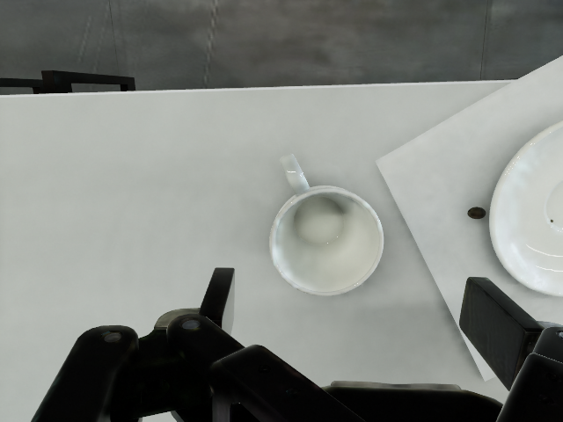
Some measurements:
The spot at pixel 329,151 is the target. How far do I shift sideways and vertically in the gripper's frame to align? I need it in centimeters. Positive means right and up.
[0.8, 3.5]
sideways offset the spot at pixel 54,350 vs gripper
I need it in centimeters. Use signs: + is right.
-18.5
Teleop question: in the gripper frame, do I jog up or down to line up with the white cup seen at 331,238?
down
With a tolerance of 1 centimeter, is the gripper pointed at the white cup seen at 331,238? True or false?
False.
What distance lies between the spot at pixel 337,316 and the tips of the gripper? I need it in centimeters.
13.8
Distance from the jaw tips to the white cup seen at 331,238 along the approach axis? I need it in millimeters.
105
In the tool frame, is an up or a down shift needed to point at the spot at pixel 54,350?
down
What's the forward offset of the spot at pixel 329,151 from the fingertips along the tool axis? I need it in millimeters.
112
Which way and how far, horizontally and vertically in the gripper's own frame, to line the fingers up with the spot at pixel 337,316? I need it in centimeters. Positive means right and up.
[1.7, -8.1]
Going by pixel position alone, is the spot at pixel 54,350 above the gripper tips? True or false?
False.
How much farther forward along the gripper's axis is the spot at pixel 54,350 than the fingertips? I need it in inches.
4.4
